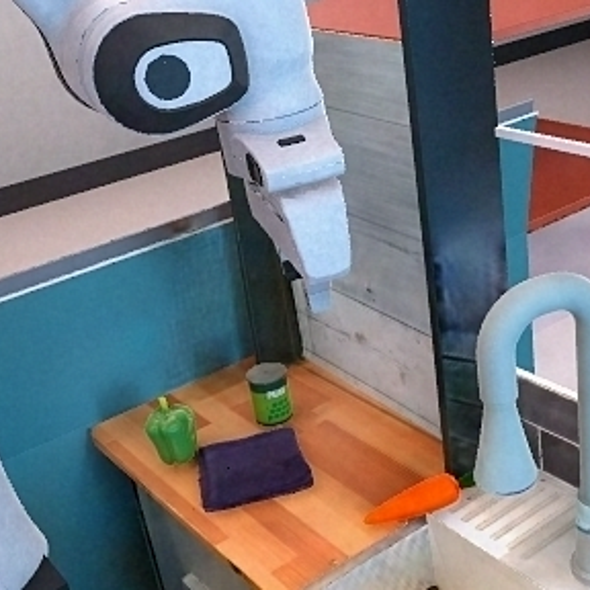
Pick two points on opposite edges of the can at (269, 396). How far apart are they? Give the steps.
True span ≈ 6.8 cm
Endpoints: (264, 362), (274, 425)
Span in the image = √((274 − 264)² + (425 − 362)²) = 64 px
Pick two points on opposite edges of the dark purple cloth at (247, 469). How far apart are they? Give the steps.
True span ≈ 10.5 cm
Endpoints: (199, 481), (304, 457)
Span in the image = √((304 − 199)² + (481 − 457)²) = 108 px
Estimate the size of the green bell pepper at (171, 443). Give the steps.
True span ≈ 6.0 cm
Endpoints: (171, 405), (171, 465)
Span in the image = 465 − 405 = 60 px
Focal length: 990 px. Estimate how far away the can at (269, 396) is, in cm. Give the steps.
Depth = focal length × true span ÷ span in the image = 990 × 6.8 ÷ 64 = 105.2 cm
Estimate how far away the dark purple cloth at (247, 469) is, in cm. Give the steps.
Depth = focal length × true span ÷ span in the image = 990 × 10.5 ÷ 108 = 96.2 cm
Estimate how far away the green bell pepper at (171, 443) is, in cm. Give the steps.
Depth = focal length × true span ÷ span in the image = 990 × 6.0 ÷ 60 = 99.0 cm
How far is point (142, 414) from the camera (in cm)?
111.0
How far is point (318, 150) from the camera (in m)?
0.743
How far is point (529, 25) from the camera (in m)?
1.890
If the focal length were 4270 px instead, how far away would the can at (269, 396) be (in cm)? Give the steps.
Depth = focal length × true span ÷ span in the image = 4270 × 6.8 ÷ 64 = 453.7 cm
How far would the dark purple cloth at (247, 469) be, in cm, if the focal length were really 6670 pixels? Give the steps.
Depth = focal length × true span ÷ span in the image = 6670 × 10.5 ÷ 108 = 648.5 cm
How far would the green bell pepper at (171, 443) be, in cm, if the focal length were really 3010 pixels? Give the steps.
Depth = focal length × true span ÷ span in the image = 3010 × 6.0 ÷ 60 = 301.0 cm
